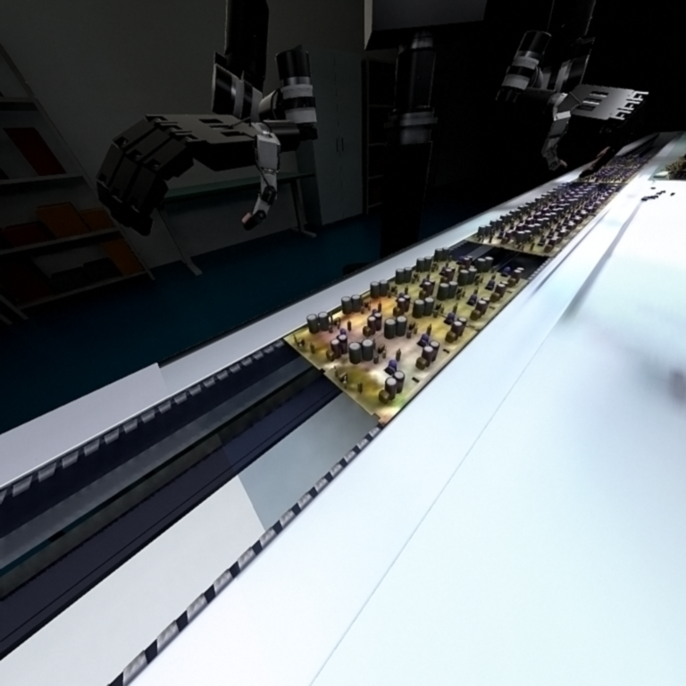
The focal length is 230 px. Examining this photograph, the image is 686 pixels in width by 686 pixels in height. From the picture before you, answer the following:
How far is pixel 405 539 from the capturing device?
0.390 ft

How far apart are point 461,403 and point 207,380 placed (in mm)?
226

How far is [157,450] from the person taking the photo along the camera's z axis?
22.0 centimetres

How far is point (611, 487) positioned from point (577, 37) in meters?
1.328

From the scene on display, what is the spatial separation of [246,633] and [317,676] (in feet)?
0.111

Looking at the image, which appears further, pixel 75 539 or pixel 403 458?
pixel 75 539

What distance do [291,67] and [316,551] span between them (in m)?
0.740

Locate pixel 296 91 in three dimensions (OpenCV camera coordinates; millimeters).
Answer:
(-96, -525, 472)

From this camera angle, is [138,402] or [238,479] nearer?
[138,402]

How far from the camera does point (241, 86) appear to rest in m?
0.615

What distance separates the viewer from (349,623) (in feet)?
0.326

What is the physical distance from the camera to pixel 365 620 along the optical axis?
3.89 inches

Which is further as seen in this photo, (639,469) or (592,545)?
(639,469)

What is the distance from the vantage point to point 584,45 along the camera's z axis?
2.392ft

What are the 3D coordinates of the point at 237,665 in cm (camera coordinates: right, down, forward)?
(-4.4, 13.3, 9.3)

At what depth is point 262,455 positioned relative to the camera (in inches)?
11.24

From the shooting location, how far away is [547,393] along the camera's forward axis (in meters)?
0.176
